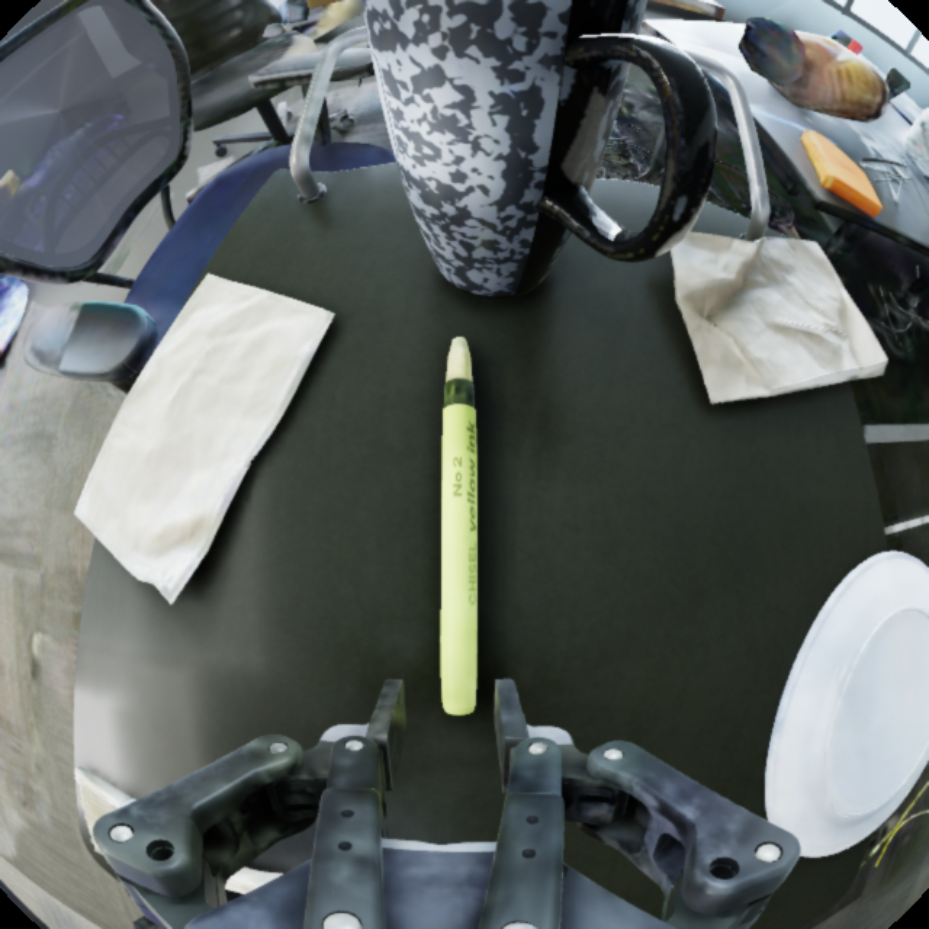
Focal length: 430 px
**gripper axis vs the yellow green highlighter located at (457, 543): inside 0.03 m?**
no

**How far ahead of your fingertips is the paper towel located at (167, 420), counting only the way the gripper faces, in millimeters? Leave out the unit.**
53

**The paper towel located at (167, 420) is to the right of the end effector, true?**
no

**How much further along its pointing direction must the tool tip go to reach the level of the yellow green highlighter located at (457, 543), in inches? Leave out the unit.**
0.9

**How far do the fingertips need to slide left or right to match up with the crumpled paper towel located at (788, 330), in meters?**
right 0.187

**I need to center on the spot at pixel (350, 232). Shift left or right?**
left

